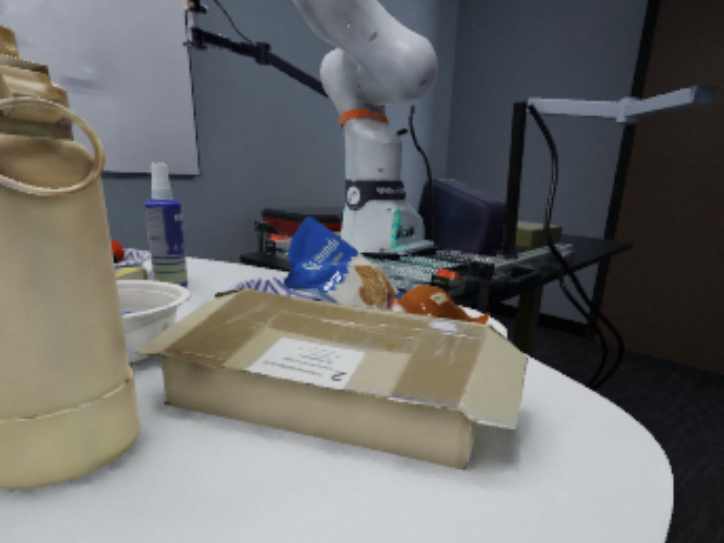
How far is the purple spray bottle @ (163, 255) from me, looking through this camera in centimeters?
74.3

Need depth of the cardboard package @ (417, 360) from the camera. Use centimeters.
33.4

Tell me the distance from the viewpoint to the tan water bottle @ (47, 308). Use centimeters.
27.0

